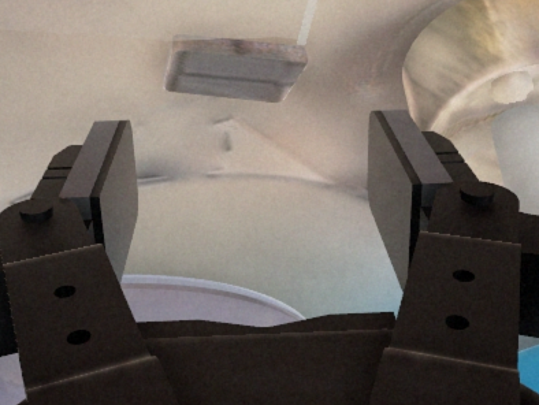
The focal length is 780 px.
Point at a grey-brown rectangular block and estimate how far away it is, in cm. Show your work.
Position in the image: (185, 62)
Opposite edges: (165, 62), (299, 75)
Size in pixels = √((299 - 165)² + (75 - 62)²) = 135 px
Real size ≈ 3.3 cm
Distance from the camera = focal length · real size / size in pixels = 780 · 3.3 / 135 = 19.1 cm
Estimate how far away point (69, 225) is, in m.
0.11
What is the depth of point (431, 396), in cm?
6.6
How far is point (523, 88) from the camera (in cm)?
16.7
